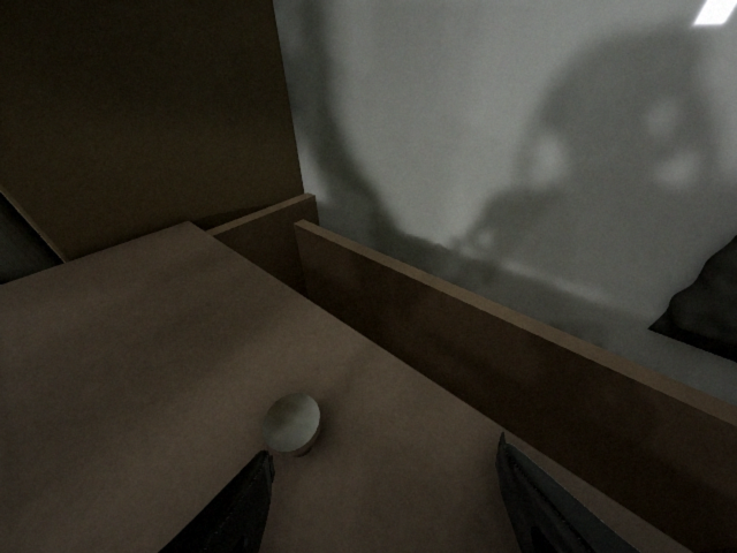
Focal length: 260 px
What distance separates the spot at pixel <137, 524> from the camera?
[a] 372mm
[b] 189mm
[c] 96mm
[c]
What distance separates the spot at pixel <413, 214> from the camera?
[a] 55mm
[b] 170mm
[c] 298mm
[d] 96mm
[c]
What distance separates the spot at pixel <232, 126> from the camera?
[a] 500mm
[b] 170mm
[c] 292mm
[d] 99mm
[c]
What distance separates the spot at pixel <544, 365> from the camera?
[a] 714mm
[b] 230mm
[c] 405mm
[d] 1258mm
[b]
